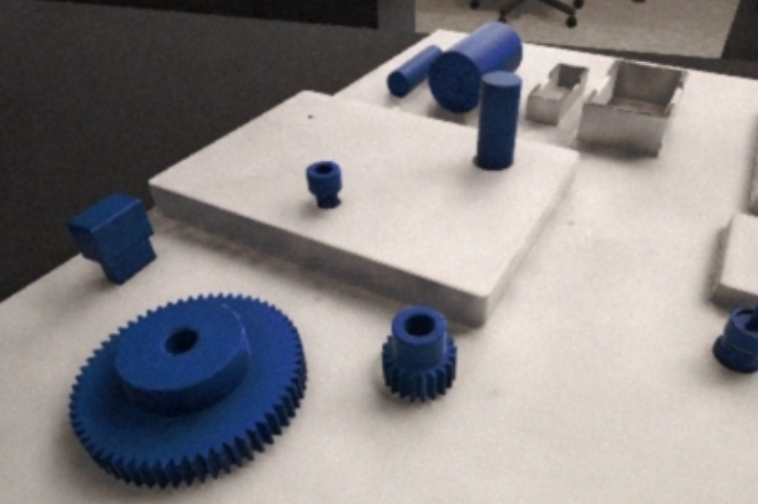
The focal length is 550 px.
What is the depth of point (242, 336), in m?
0.150
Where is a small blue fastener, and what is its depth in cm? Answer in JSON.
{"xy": [323, 180], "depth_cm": 19.9}
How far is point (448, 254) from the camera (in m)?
0.187
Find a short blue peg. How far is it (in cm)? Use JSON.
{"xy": [501, 89], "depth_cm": 20.7}
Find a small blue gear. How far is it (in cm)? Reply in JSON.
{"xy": [421, 341], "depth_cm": 14.8}
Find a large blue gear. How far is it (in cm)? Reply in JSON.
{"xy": [144, 425], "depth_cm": 14.1}
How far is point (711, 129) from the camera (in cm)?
28.8
